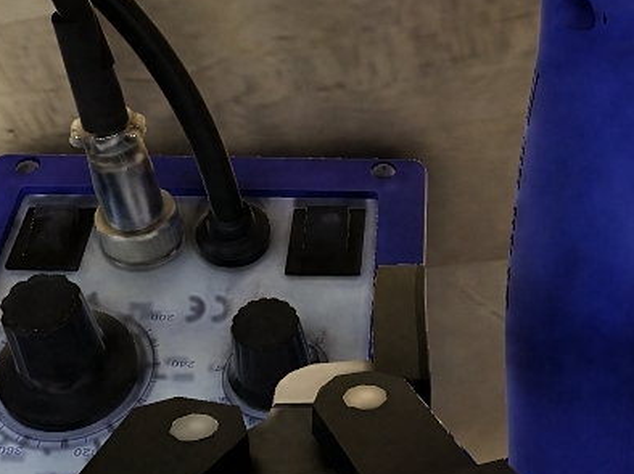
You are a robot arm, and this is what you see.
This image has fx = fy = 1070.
Checking: how far is the black cable at (193, 124) from my camera right now? Round it.
Answer: 8 in.
How far from the camera would you say the surface at (264, 312) is? Round it.
Answer: 8 in.
Could you estimate how far the surface at (163, 228) is from the camera? Round it.
Answer: 9 in.
What's the distance to the surface at (74, 214) from the camera position? Round it.
Answer: 9 in.
Guess how far the surface at (7, 222) is from the lens. Round it.
Answer: 9 in.
